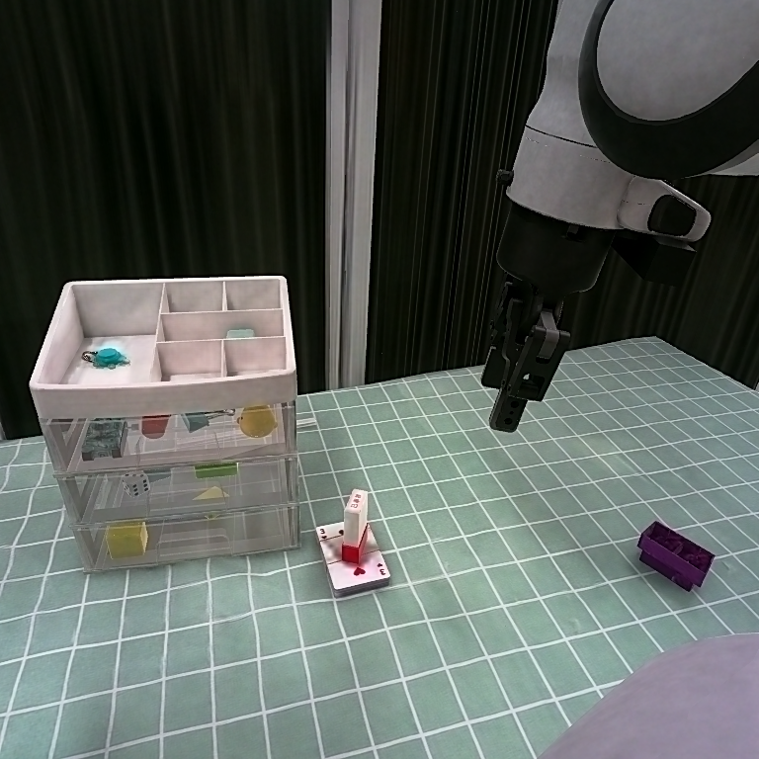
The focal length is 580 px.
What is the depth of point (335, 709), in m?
0.455
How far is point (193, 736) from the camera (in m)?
0.432
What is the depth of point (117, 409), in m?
0.476
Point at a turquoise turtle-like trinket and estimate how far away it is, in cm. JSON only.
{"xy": [115, 357], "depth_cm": 54.1}
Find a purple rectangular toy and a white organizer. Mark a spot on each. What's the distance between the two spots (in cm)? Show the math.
Purple rectangular toy: at (677, 568), depth: about 56.4 cm
White organizer: at (195, 362), depth: about 53.0 cm
Offset in the image plane: about 50.2 cm
Depth offset = 56.4 - 53.0 = 3.4 cm
Distance = sqrt(offset in the image plane^2 + depth offset^2) = sqrt(50.2^2 + 3.4^2) = 50.3 cm
